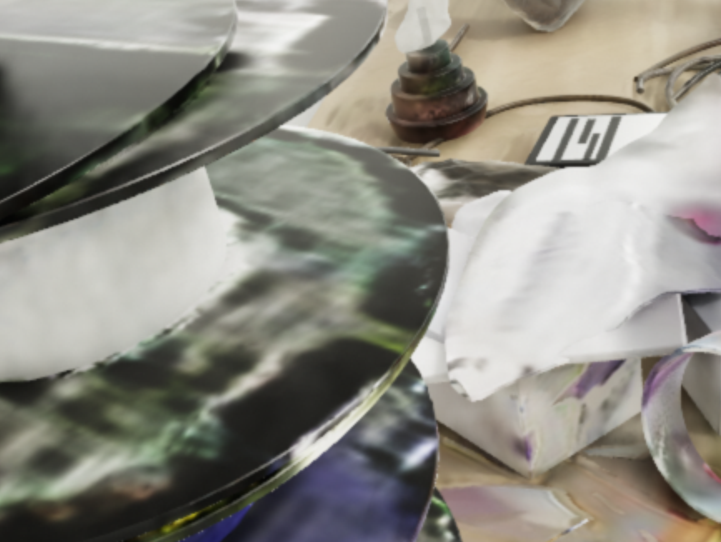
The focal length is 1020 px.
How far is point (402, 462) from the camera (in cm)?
30.3
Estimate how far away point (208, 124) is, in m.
0.193
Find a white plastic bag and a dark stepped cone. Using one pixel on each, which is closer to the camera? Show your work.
White plastic bag: pixel (638, 220), depth ≈ 60.3 cm
Dark stepped cone: pixel (442, 95), depth ≈ 92.2 cm
Compare the depths: 60.3 < 92.2
Closer to the camera: white plastic bag
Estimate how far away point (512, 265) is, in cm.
59.4
